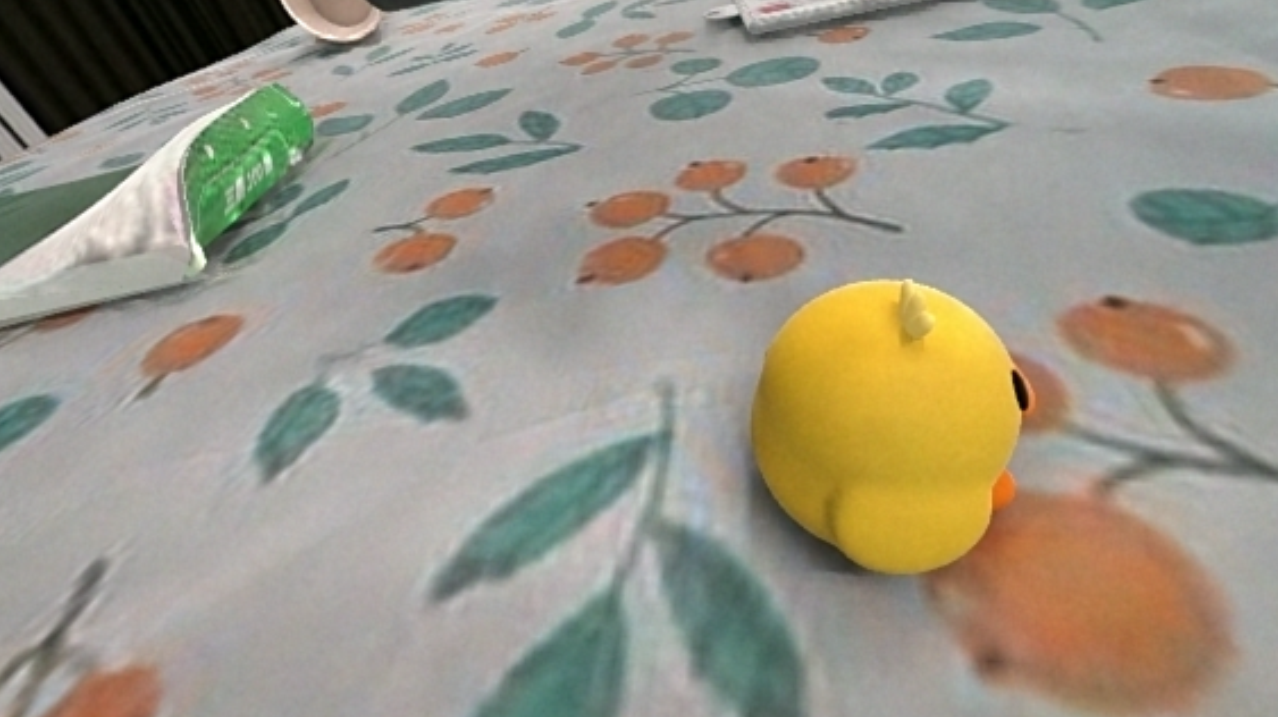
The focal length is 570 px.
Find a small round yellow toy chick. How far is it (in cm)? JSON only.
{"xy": [884, 432], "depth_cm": 5.7}
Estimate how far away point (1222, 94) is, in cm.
14.1
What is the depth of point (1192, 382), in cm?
8.4
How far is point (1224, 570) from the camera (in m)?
0.065
